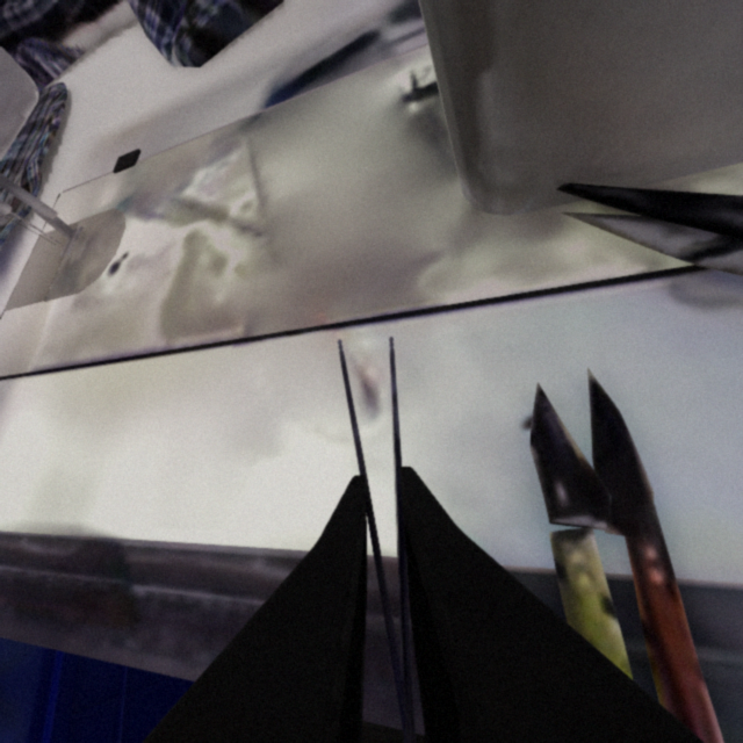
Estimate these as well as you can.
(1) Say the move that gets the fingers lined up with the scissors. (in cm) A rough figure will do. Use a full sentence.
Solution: The in-plane displacement between the gripper axis and the scissors amounts to 9 centimeters to the right and 6 centimeters up.
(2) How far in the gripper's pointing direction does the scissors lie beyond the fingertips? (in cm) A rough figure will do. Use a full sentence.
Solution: Ignoring sideways offset, the scissors are ahead of the fingertips along the gripper's axis by 5 centimeters.
